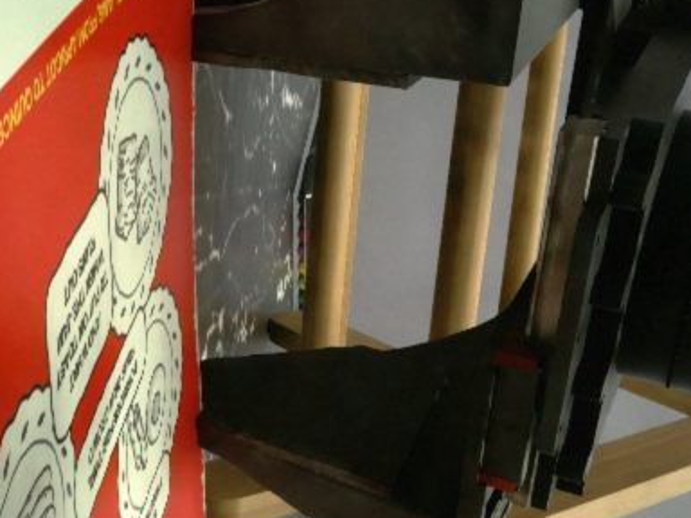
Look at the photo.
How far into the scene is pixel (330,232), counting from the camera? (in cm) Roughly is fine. 40 centimetres
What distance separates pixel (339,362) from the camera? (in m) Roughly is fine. 0.26 metres
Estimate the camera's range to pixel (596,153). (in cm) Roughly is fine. 18 centimetres
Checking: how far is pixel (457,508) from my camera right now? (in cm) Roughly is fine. 22 centimetres
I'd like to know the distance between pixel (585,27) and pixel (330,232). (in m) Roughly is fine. 0.20 metres
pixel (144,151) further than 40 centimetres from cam no
